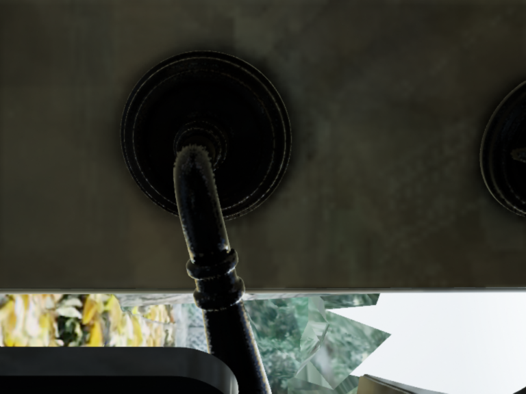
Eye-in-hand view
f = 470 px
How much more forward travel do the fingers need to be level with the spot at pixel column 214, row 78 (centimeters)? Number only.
6.5
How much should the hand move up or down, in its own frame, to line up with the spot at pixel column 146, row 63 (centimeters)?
up 8.7
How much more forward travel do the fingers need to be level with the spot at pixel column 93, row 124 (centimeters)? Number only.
7.5
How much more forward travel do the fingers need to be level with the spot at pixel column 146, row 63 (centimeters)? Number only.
7.9
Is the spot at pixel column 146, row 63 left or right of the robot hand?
left
